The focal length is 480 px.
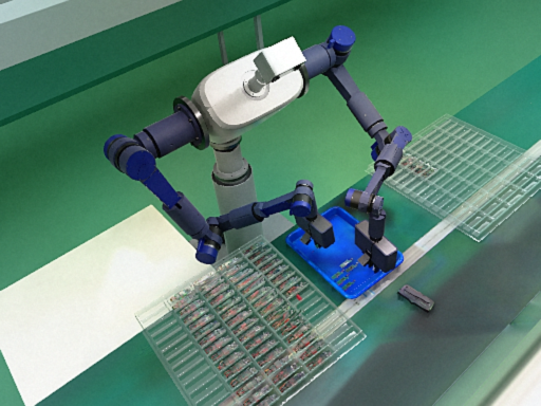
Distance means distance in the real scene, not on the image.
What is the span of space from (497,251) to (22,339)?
1.547m

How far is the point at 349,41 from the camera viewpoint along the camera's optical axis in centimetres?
155.3

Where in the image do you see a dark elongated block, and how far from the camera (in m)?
[420,302], 1.422 m

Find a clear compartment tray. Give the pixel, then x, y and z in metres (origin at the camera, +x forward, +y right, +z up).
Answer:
(484, 182), at (1.774, 0.797, 0.077)

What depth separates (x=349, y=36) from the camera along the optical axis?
156.2cm

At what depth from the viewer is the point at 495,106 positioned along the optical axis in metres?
2.107

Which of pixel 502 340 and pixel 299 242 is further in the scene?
pixel 299 242

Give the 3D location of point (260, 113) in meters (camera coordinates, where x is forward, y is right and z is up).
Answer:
(1.368, -0.029, 0.257)

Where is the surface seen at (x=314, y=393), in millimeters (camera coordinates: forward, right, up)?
(1276, 117, -511)

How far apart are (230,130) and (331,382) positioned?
2.448 ft

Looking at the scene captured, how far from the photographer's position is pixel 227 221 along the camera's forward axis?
1.486m

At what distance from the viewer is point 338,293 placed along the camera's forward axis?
58.56 inches

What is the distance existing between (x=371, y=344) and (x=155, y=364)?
622 millimetres

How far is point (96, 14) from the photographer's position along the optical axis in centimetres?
67.3

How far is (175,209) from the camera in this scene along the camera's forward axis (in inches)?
52.77

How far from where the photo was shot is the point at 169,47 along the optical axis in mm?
2823

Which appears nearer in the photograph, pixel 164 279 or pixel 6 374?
pixel 164 279

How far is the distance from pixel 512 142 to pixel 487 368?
3.366 feet

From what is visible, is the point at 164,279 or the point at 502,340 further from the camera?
the point at 164,279
